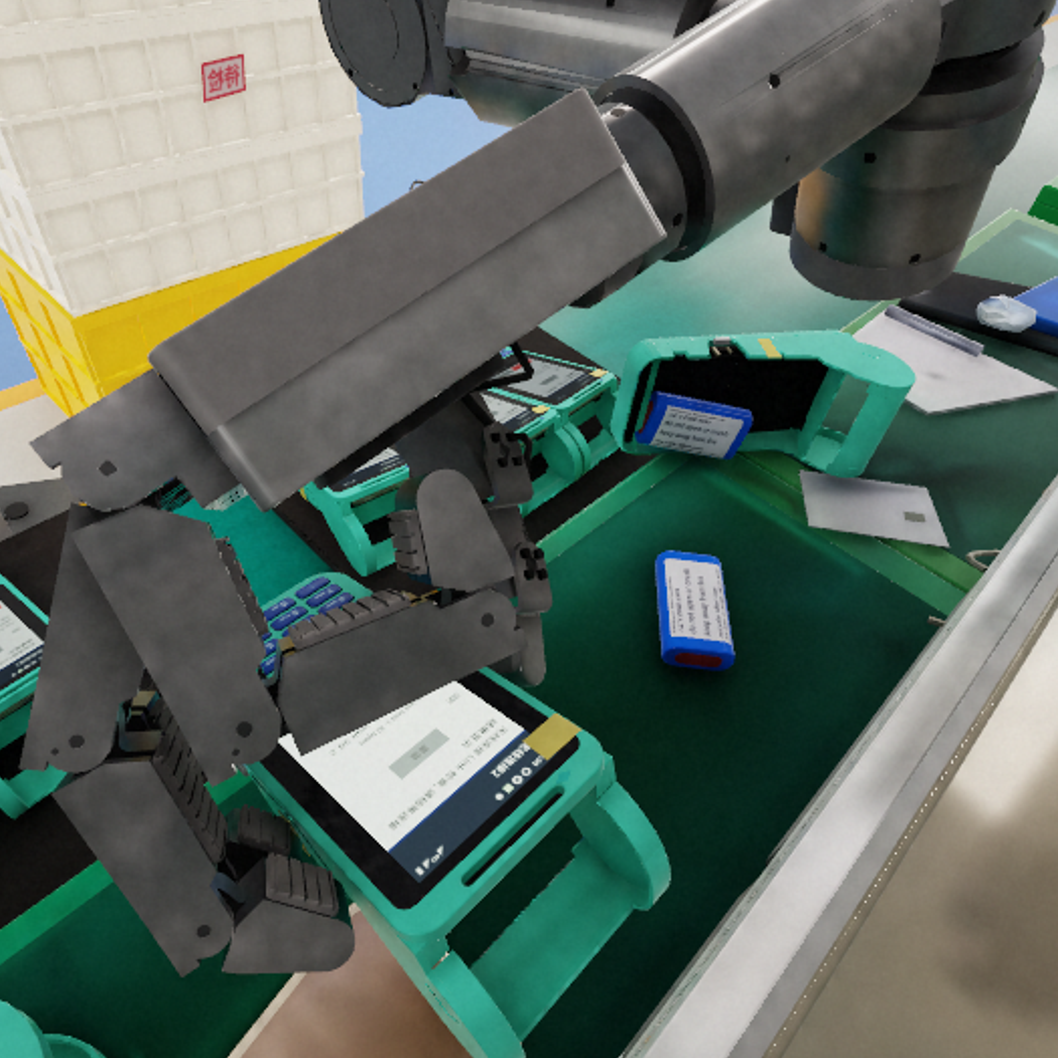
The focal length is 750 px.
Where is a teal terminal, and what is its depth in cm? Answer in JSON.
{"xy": [357, 805], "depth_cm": 21.1}
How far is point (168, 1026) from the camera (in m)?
0.264
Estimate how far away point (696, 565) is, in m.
0.409
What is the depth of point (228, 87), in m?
1.233
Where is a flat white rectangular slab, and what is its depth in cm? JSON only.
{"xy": [956, 377], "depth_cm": 58.5}
